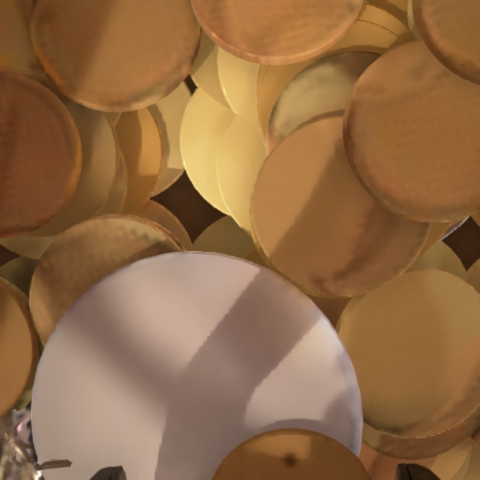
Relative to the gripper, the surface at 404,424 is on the right.
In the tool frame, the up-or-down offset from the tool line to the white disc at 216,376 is 1 cm up.
